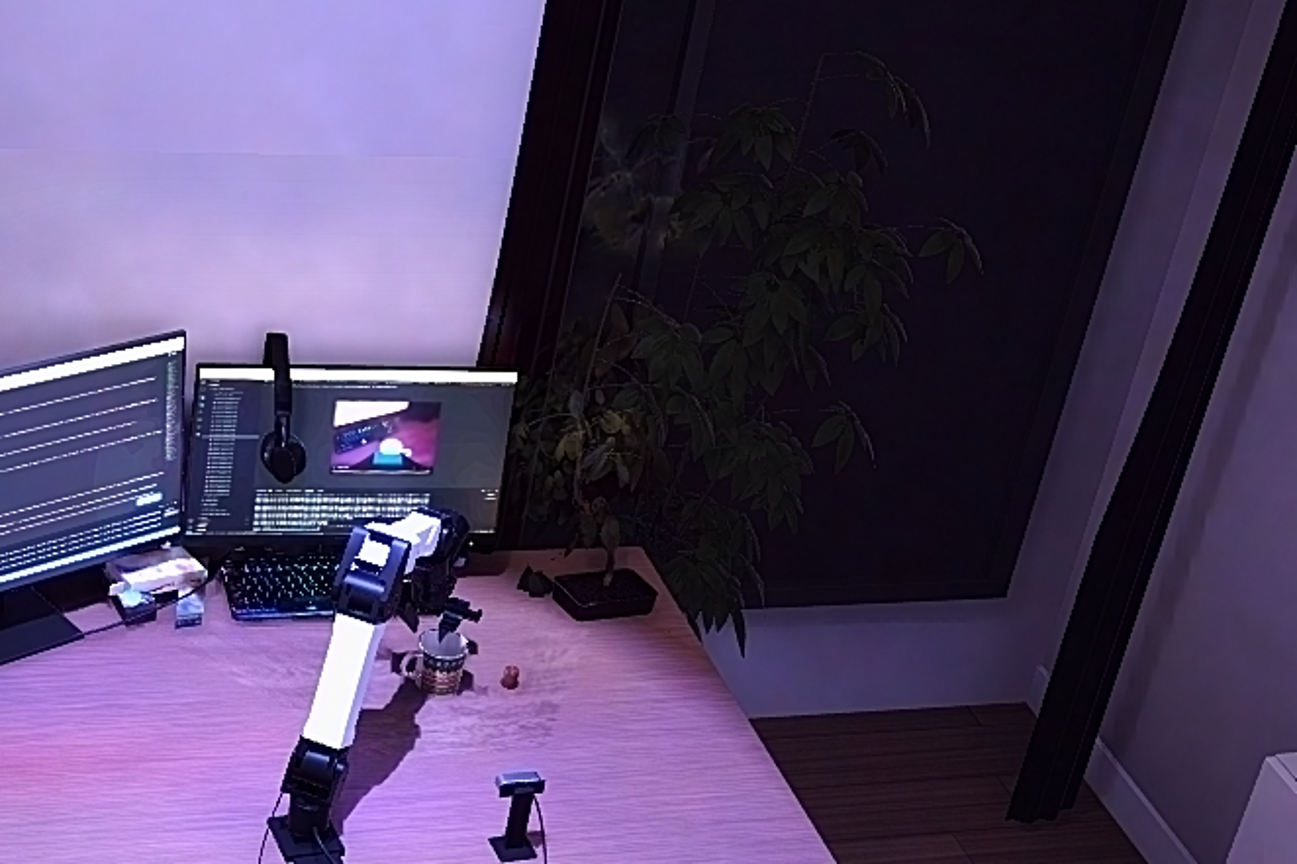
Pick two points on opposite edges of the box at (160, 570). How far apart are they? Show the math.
Actual size ≈ 14.9 cm
Endpoints: (109, 580), (199, 563)
Size in pixels = √((199 - 109)² + (580 - 563)²) = 92 px
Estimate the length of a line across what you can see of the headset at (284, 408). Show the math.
Actual size ≈ 24.2 cm
Endpoints: (284, 333), (284, 483)
Size in pixels = 483 - 333 = 150 px
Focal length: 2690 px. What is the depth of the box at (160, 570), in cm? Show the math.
Depth = focal length · actual size / size in pixels = 2690 · 14.9 / 92 = 435.7 cm
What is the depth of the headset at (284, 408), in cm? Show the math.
Depth = focal length · actual size / size in pixels = 2690 · 24.2 / 150 = 434.0 cm
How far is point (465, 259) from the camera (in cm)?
440.7
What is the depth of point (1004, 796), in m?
5.66
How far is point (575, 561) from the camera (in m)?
4.75
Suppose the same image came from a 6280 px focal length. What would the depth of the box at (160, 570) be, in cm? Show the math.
Depth = focal length · actual size / size in pixels = 6280 · 14.9 / 92 = 1017.1 cm
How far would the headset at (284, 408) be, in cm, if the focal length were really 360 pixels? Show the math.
Depth = focal length · actual size / size in pixels = 360 · 24.2 / 150 = 58.1 cm
